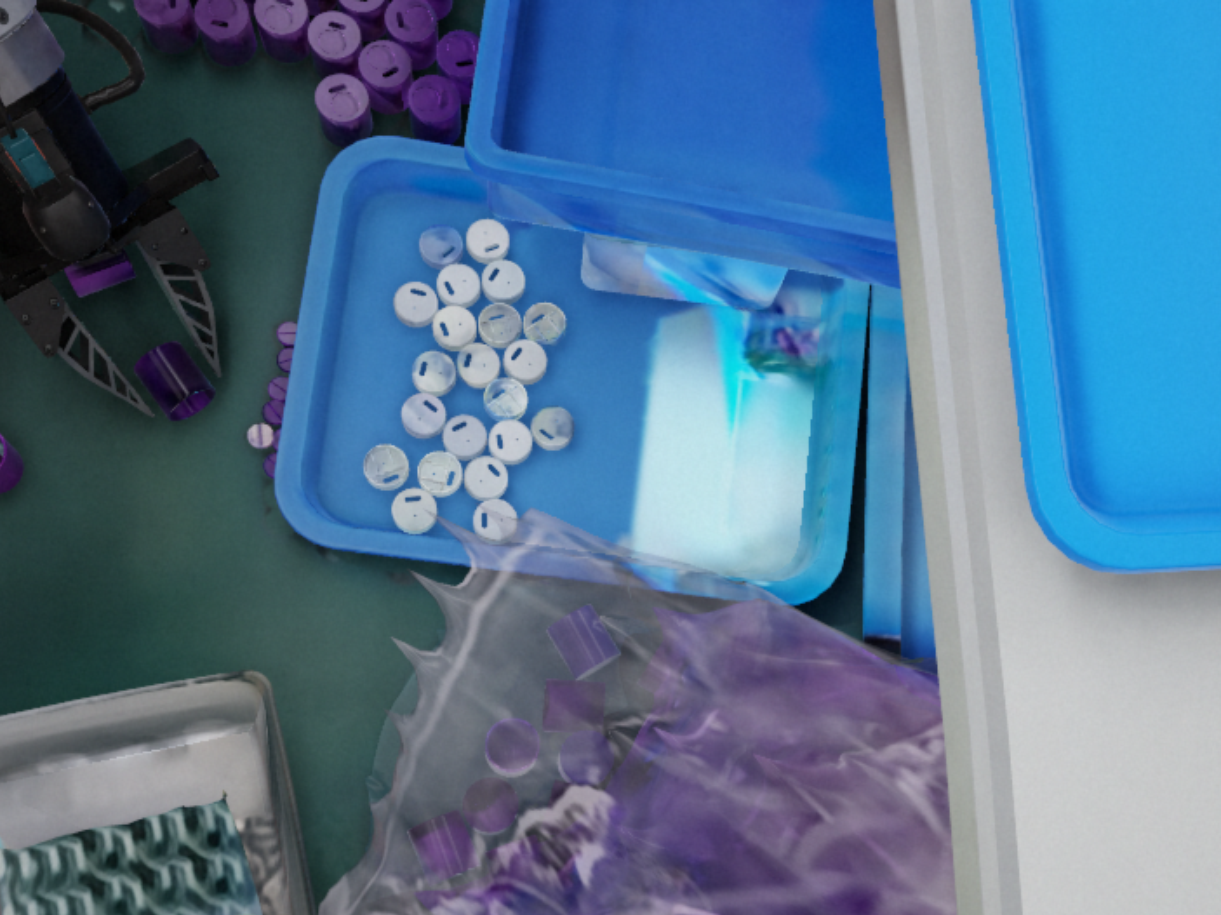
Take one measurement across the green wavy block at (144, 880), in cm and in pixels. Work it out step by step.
Physical span ≈ 11.6 cm
Opposite edges: (0, 903), (248, 864)
Span in pixels = sqrt((248 - 0)^2 + (903 - 864)^2) = 251 px
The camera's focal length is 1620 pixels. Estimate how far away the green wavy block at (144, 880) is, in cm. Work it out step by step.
Distance = focal length * physical span / span in pixels = 1620 * 11.6 / 251 = 74.9 cm
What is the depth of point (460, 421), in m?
0.854
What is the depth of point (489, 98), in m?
0.740
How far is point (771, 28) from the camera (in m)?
0.868
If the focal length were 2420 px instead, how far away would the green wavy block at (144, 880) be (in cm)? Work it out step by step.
Distance = focal length * physical span / span in pixels = 2420 * 11.6 / 251 = 111.8 cm
